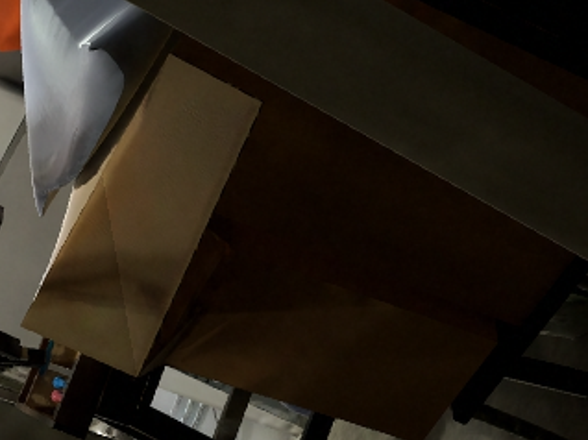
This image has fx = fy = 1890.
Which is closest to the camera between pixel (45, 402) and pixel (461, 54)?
Pixel (461, 54)
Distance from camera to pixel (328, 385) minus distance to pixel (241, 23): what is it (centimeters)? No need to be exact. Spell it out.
Forty-eight centimetres
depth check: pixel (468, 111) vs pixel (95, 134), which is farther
Pixel (95, 134)
